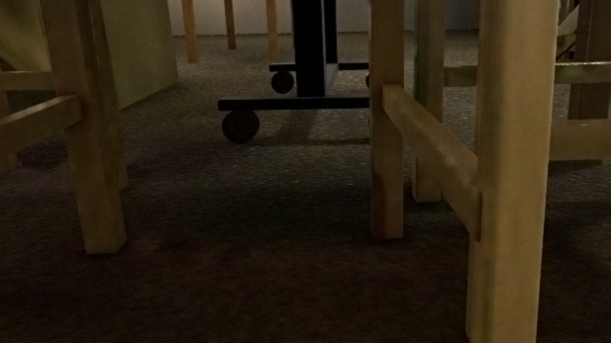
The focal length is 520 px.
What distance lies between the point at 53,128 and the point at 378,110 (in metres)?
0.348

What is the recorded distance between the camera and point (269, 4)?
8.834 feet

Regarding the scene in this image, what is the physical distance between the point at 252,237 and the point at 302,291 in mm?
156

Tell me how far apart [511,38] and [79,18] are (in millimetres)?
511

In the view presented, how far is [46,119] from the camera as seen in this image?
0.535m

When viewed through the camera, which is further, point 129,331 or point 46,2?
point 46,2

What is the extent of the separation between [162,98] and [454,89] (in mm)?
983

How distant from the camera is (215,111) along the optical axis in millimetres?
1529

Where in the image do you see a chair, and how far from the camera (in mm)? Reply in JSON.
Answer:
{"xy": [518, 54], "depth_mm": 225}

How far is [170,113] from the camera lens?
5.010 ft

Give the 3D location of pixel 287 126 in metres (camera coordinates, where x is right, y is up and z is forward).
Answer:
(-0.042, 0.114, 1.306)

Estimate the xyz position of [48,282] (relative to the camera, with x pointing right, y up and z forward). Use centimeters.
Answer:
(-28.8, -12.5, 61.3)

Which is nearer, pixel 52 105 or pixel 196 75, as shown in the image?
pixel 52 105

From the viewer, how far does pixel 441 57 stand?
706 mm

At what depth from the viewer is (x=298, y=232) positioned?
69.9 centimetres

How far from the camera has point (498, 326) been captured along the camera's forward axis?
261 mm

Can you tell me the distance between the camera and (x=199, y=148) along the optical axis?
113.6 centimetres

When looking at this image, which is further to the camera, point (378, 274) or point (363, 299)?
point (378, 274)
